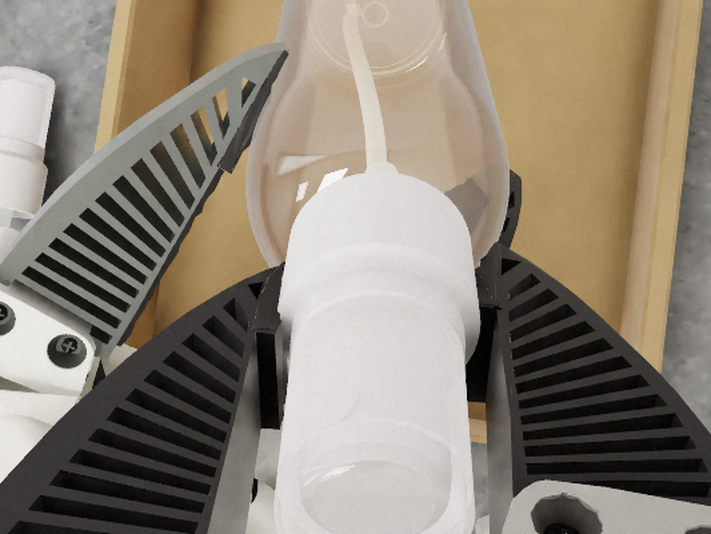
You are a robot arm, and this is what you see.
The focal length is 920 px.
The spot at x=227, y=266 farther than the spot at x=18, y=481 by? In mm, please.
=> 205 mm
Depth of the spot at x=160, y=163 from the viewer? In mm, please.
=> 132 mm
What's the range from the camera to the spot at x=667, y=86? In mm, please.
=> 223 mm
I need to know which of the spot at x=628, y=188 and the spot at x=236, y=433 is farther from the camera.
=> the spot at x=628, y=188
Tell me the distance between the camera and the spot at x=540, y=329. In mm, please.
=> 101 mm
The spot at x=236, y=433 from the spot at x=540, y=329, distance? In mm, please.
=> 36 mm
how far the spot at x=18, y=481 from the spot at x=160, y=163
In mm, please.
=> 63 mm
